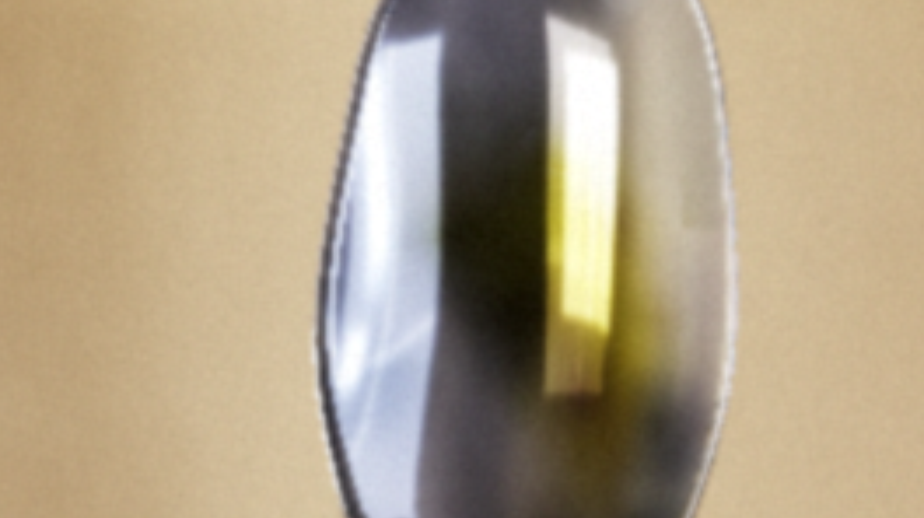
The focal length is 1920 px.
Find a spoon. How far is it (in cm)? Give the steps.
Pixel: (582, 288)
Edge pixels: (336, 493), (702, 493)
Span in pixels = 702 - 336 = 366 px
True span ~ 2.6 cm
Depth = focal length * true span / span in pixels = 1920 * 2.6 / 366 = 13.6 cm
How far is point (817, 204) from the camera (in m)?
0.50
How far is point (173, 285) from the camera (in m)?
0.50
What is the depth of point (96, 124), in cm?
49.5
